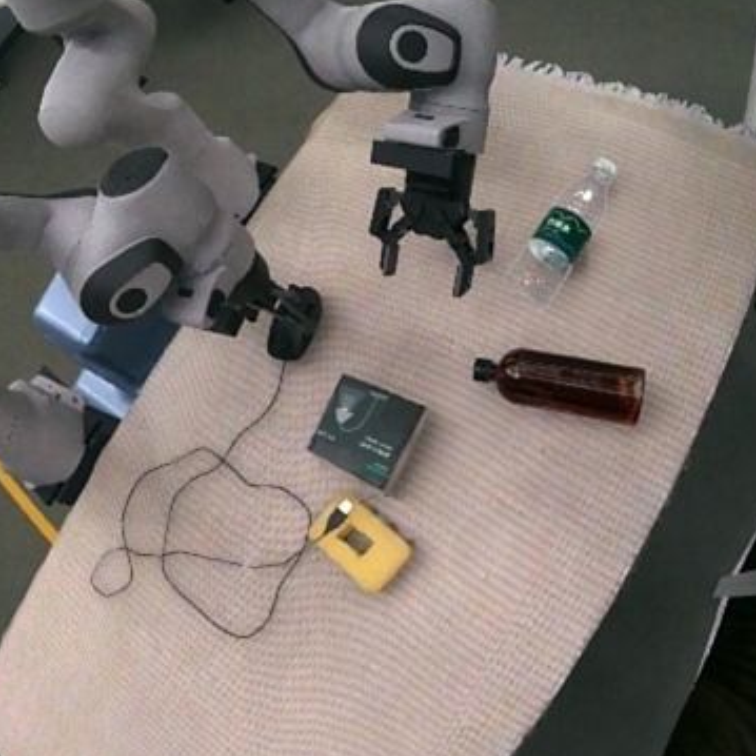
the yellow sponge at (363, 567)–the clear water bottle at (538, 268) distance ... 39.5 cm
the brown bottle at (538, 390)–the dark grey box at (354, 447) distance ... 21.1 cm
the yellow sponge at (363, 567) real width ... 7.2 cm
width of the dark grey box at (354, 447) in scene ... 11.0 cm
